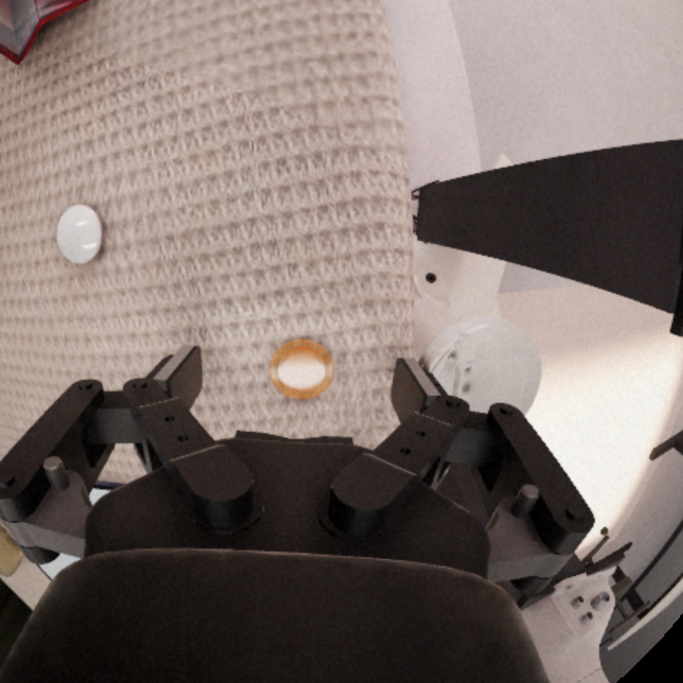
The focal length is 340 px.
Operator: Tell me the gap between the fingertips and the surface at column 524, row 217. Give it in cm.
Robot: 39.9cm
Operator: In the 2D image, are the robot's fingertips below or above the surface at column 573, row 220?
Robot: below
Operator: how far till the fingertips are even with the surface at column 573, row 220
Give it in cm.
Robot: 15.6cm
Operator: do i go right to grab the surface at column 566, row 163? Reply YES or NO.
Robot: YES
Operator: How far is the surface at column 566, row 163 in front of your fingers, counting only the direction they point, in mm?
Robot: 175mm
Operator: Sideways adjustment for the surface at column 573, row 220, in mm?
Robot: right by 294mm
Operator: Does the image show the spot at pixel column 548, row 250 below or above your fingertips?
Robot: above
